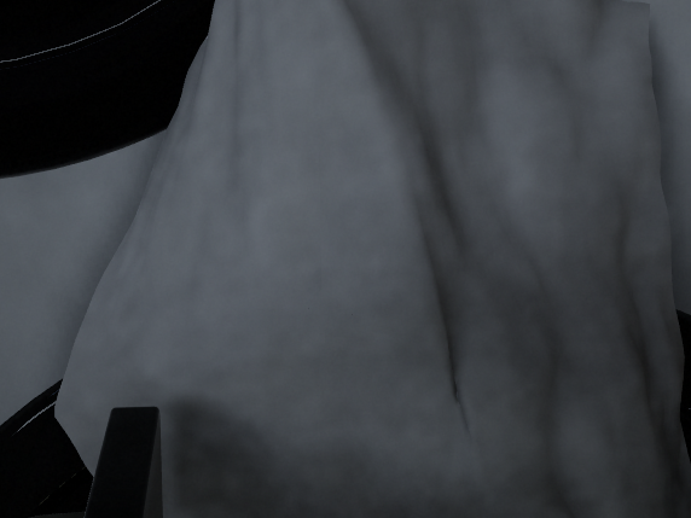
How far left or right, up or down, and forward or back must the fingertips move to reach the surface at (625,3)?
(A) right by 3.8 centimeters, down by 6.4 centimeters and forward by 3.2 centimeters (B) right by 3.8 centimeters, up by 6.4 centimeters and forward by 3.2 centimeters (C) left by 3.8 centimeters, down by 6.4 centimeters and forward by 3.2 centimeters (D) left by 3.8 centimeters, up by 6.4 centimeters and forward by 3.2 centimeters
B
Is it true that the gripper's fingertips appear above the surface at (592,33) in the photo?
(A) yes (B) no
B
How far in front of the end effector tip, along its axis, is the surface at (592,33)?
2.4 centimeters
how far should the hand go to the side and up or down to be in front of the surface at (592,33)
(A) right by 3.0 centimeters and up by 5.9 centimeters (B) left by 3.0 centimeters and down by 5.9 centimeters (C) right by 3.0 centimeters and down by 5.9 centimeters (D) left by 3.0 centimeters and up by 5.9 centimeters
A
